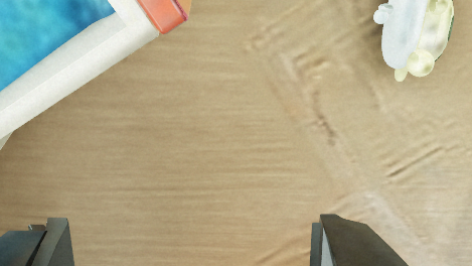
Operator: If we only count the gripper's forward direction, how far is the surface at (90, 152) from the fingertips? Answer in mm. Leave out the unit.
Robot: 137
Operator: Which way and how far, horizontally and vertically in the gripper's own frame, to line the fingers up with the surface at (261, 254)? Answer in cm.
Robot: right 2.3, down 9.2
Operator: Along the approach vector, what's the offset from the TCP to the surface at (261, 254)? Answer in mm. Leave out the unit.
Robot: 145
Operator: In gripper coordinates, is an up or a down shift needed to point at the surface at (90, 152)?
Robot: down
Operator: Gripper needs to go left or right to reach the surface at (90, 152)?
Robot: left
